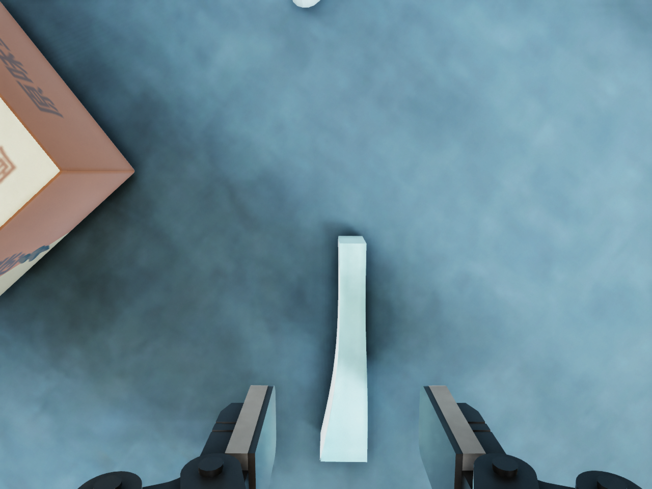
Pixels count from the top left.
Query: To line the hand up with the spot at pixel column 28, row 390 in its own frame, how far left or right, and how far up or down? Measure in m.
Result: 0.120 meters left; 0.012 meters down
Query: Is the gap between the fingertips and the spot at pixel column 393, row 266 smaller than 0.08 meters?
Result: Yes
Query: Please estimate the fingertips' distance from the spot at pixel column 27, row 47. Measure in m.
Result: 0.156 meters
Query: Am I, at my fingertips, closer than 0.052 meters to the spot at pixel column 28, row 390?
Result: No
